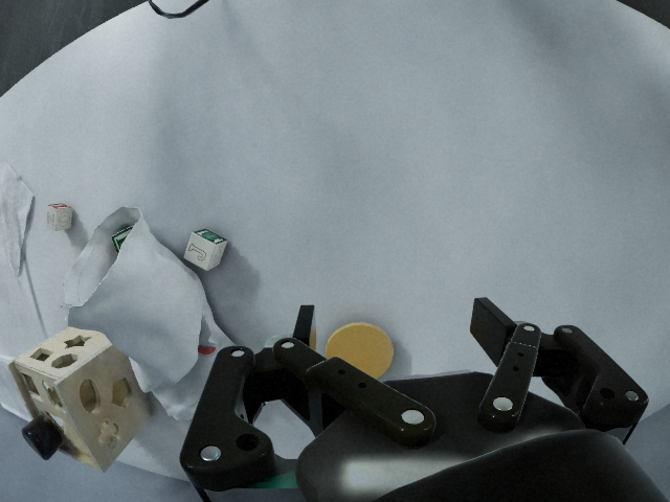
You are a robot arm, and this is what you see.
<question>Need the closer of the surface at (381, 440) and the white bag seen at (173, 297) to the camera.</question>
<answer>surface at (381, 440)</answer>
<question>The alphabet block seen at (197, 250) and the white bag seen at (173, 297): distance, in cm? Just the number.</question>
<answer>5.6</answer>
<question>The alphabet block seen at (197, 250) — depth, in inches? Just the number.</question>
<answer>11.3</answer>
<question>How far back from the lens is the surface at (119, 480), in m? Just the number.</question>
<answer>0.370</answer>
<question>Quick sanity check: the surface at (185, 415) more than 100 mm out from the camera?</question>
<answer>yes</answer>
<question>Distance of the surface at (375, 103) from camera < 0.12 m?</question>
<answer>no</answer>
